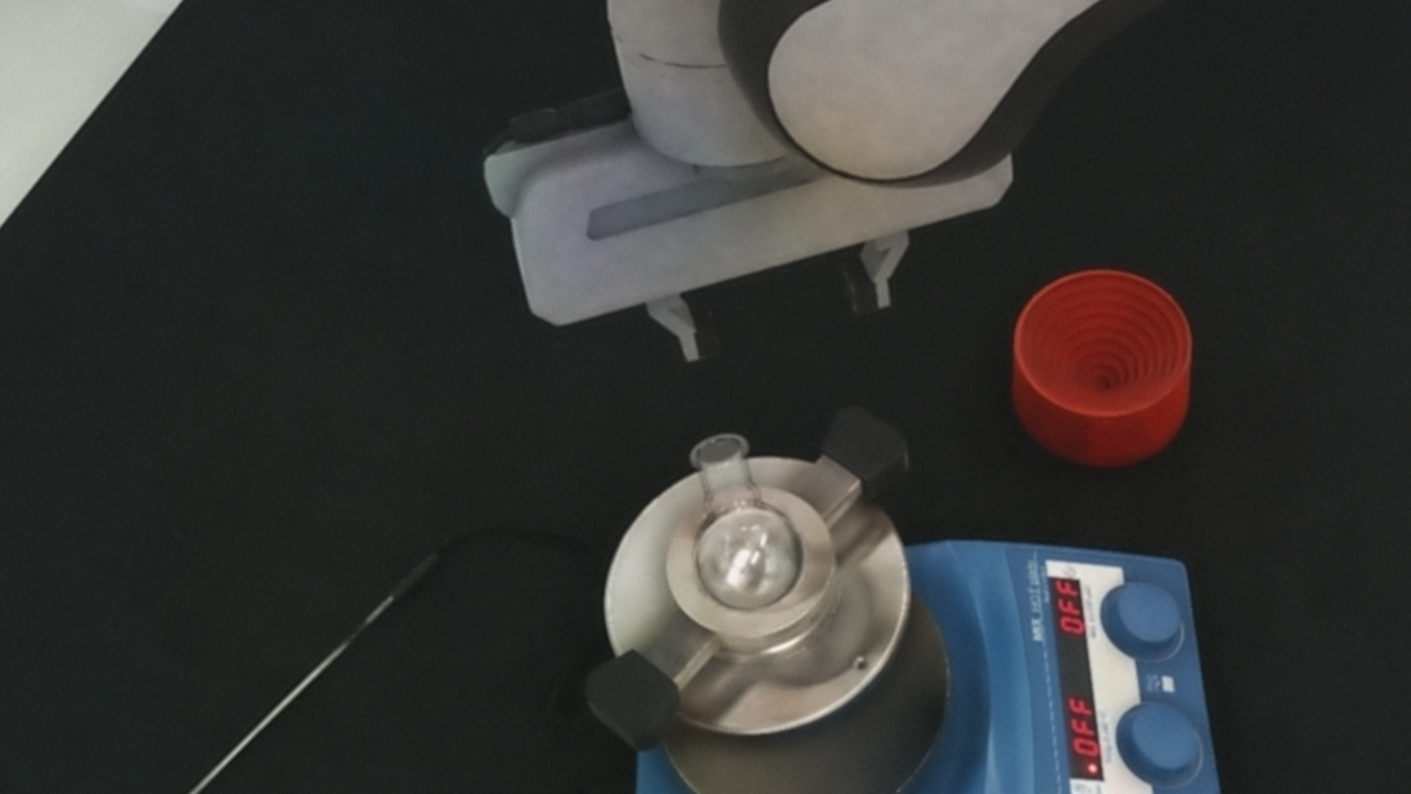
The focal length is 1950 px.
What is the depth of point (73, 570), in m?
1.059
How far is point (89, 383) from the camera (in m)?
1.138
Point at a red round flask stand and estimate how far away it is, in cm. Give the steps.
Location: (1121, 390)
Edges: (1097, 466), (1105, 271)
Span in the image = √((1105 - 1097)² + (466 - 271)²) = 195 px
Actual span ≈ 10.7 cm
Depth = focal length · actual span / span in the image = 1950 · 10.7 / 195 = 107.0 cm
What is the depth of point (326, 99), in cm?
126.8
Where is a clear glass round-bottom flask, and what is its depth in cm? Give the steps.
Location: (732, 556)
Edges: (744, 438), (748, 610)
Span in the image = √((748 - 744)² + (610 - 438)²) = 172 px
Actual span ≈ 7.8 cm
Depth = focal length · actual span / span in the image = 1950 · 7.8 / 172 = 88.4 cm
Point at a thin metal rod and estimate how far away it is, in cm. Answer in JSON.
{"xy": [224, 763], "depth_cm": 97.6}
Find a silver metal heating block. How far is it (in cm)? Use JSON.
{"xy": [740, 681], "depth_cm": 88.4}
